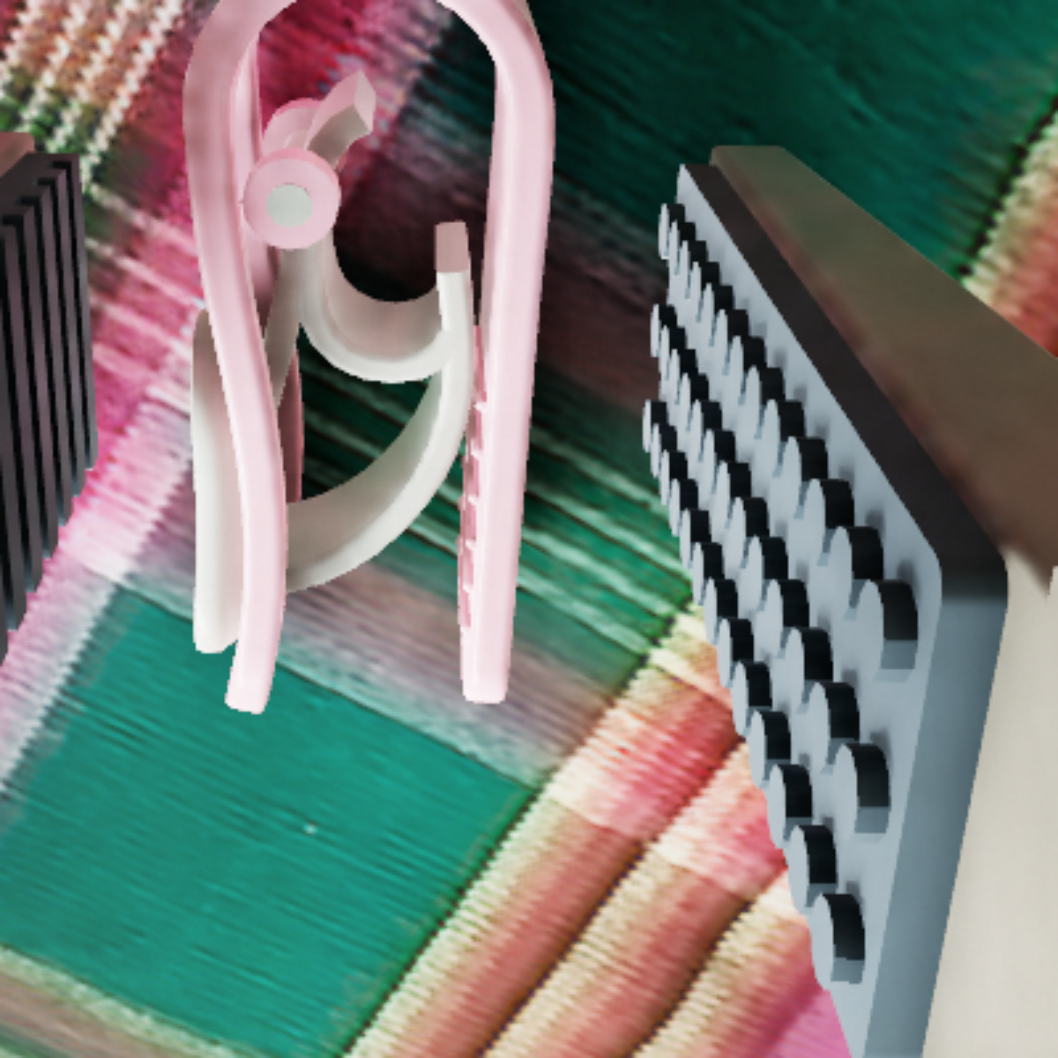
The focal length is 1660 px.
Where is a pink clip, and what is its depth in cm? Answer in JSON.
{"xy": [236, 450], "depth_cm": 10.1}
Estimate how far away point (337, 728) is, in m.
0.13
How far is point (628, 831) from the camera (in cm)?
13.8
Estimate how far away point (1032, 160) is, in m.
0.11
